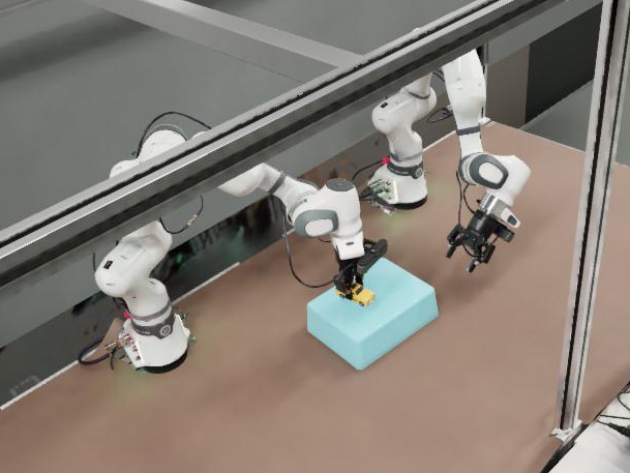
Is pixel (578, 321) or the yellow toy car seen at (358, 294) the nearer one? -> pixel (578, 321)
Measure the straight-line distance from the yellow toy car seen at (358, 294) to pixel (383, 308). [meters] Roughly is fine. -> 0.1
Okay, pixel (534, 268) versus pixel (493, 375): which one's closer to the camera? -> pixel (493, 375)
Pixel (296, 263) is less than 1.2 metres from camera, true? Yes or no? -> No.
What's the distance from my viewpoint to pixel (36, 405) in meters? Roughly is fine. -> 2.1
How far is pixel (280, 340) from where the picture was taken in meters? Roughly is fine. -> 2.2
